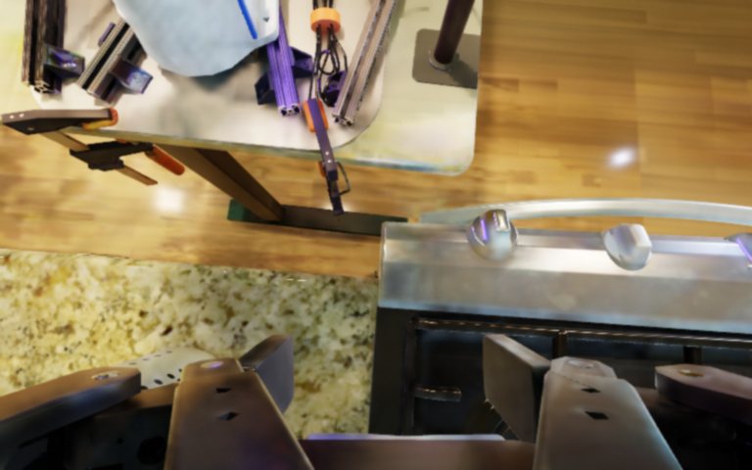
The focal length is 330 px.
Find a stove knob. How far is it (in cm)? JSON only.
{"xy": [489, 232], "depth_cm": 31.7}
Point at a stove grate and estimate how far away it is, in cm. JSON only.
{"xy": [692, 355], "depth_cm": 31.4}
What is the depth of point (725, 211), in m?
0.41
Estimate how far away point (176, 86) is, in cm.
41.0
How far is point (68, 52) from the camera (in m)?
0.40
